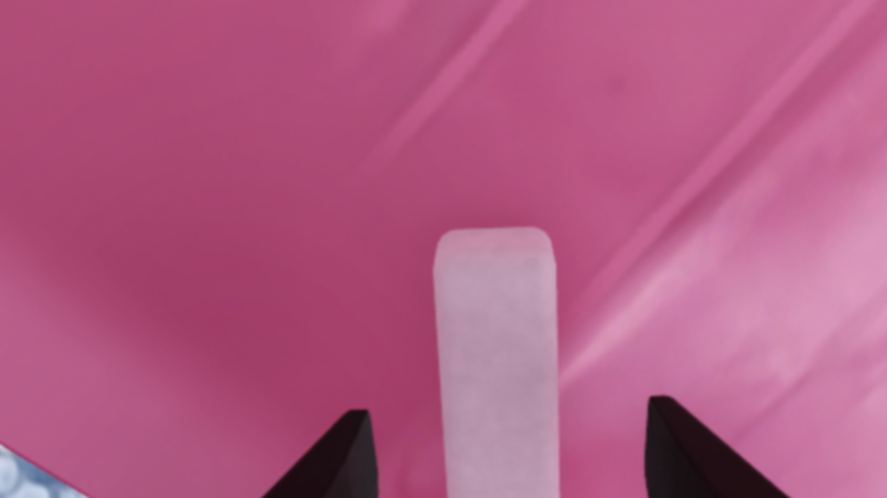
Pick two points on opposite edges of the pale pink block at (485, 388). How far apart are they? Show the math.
Actual span ≈ 1.7 cm
Endpoints: (440, 390), (557, 387)
Span in pixels = sqrt((557 - 440)^2 + (390 - 387)^2) = 117 px
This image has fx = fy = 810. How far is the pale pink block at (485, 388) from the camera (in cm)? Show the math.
Distance from the camera = focal length * actual span / span in pixels = 810 * 1.7 / 117 = 11.8 cm
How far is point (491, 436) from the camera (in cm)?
11.7
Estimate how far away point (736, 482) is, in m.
0.08
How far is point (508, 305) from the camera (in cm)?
11.1
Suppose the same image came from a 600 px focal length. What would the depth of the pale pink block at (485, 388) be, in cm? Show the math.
Distance from the camera = focal length * actual span / span in pixels = 600 * 1.7 / 117 = 8.7 cm
